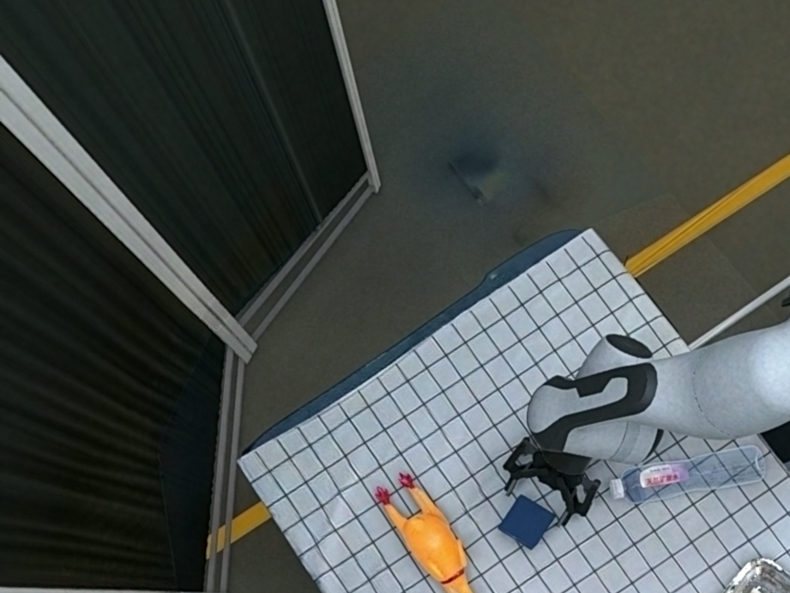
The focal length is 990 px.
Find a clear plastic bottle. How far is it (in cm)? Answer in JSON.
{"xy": [672, 478], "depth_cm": 153.1}
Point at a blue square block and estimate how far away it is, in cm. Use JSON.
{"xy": [521, 525], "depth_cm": 153.7}
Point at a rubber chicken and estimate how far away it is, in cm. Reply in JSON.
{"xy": [438, 561], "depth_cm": 152.1}
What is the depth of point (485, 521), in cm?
159.2
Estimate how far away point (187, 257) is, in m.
1.842
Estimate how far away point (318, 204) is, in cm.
222.1
